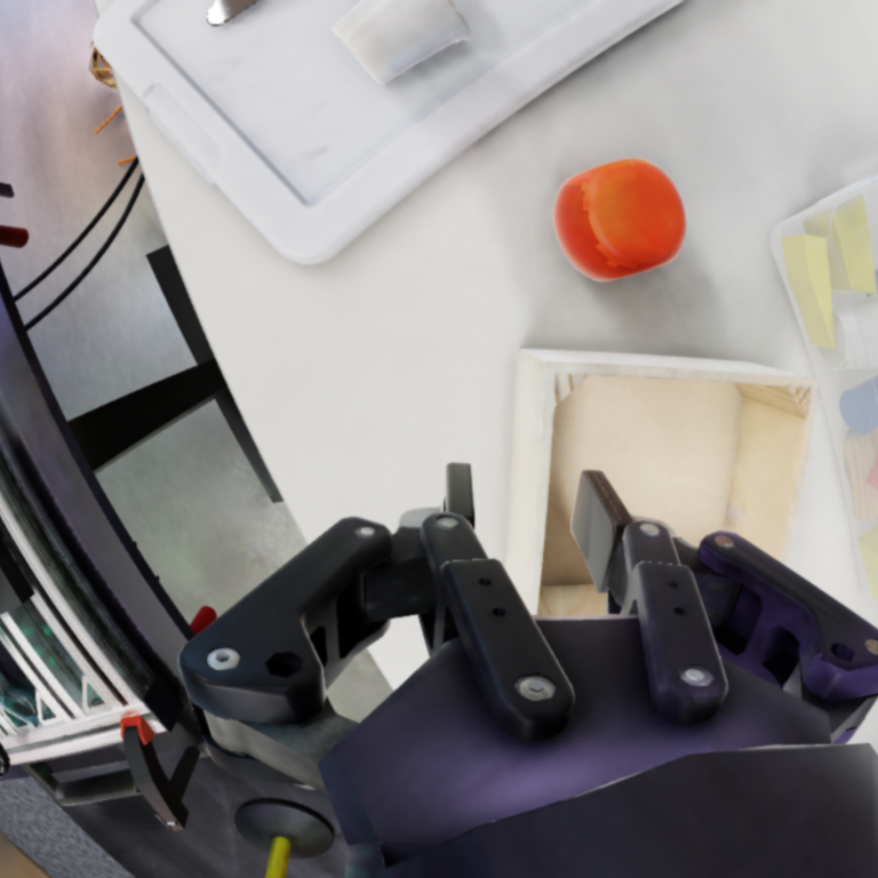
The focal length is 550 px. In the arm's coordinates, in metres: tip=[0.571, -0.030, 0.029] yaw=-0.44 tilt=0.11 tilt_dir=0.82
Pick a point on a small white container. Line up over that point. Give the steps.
Small white container: at (391, 52)
Where the gripper would land: (482, 422)
Gap right in the image ≈ -0.054 m
Gap up in the image ≈ 0.165 m
Image right, in the arm's axes = (cos(yaw), sin(yaw)) = (cos(-0.44), sin(-0.44)) = (0.905, -0.426)
Image up, in the arm's axes = (-sin(yaw), cos(yaw)) = (0.426, 0.905)
Move = gap right · image right + gap up · image up = -0.054 · (0.905, -0.426) + 0.165 · (0.426, 0.905) = (0.021, 0.172) m
New position = tip + move = (0.571, -0.030) + (0.021, 0.172) = (0.592, 0.142) m
Distance to move = √(0.021² + 0.172²) = 0.173 m
Already lined up (within 0.02 m)? 0.173 ≥ 0.02, so no
